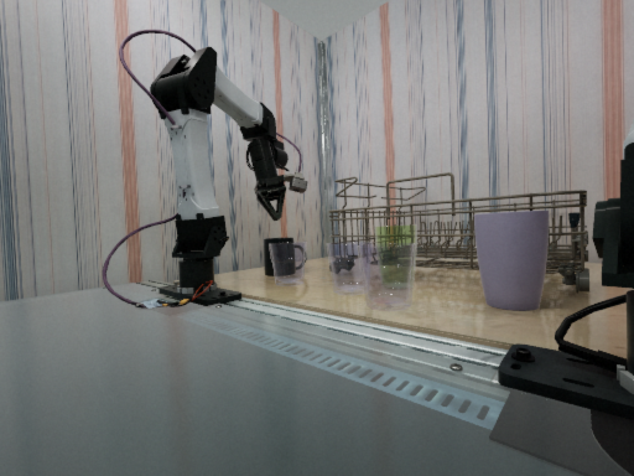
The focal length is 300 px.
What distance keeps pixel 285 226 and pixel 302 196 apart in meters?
0.16

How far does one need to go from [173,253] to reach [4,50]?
21.59 inches

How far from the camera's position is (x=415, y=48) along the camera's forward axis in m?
1.08

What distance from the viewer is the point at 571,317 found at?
23.2 centimetres

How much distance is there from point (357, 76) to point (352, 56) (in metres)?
0.09

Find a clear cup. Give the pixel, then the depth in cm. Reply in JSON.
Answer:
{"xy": [382, 288], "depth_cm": 41.3}

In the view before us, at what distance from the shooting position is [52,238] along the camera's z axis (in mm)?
670

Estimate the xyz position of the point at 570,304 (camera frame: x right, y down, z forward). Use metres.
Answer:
(0.343, 0.090, 0.411)

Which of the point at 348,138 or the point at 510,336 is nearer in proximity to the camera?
the point at 510,336

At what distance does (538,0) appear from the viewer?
843mm

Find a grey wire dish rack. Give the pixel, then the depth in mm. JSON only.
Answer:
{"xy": [568, 269], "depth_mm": 462}

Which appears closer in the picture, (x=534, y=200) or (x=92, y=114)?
(x=92, y=114)

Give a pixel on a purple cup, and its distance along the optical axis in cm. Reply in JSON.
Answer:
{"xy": [523, 264], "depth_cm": 37.8}

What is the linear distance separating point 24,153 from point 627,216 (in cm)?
93.8

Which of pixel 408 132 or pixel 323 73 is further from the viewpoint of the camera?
pixel 323 73

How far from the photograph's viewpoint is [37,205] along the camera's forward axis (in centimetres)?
65.2

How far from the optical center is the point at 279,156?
2.706 ft

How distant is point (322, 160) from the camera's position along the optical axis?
1348 mm

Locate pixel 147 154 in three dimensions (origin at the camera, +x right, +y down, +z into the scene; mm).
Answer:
(-456, -225, 818)

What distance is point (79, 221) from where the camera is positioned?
2.318 feet
